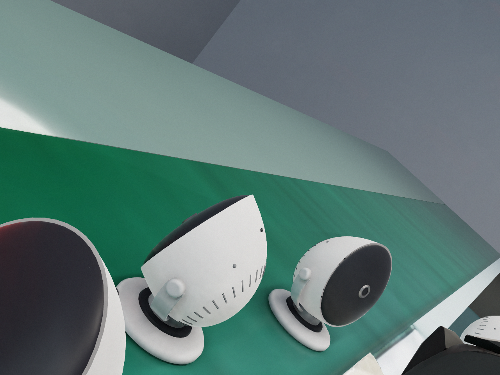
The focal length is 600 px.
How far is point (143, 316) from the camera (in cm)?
50.5
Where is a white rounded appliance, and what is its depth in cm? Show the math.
Location: (215, 238)
Opposite edges: (136, 343), (260, 214)
Size in the image = √((260 − 136)² + (343 − 214)²) = 179 px
True size ≈ 14.6 cm
Distance = focal length × true size ÷ size in the image = 600 × 14.6 ÷ 179 = 48.9 cm
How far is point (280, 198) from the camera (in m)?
1.138
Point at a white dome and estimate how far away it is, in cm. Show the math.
Location: (354, 268)
Opposite edges: (287, 331), (376, 242)
Size in the image = √((376 − 287)² + (331 − 242)²) = 126 px
True size ≈ 14.7 cm
Distance = focal length × true size ÷ size in the image = 600 × 14.7 ÷ 126 = 70.0 cm
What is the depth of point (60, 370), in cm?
24.0
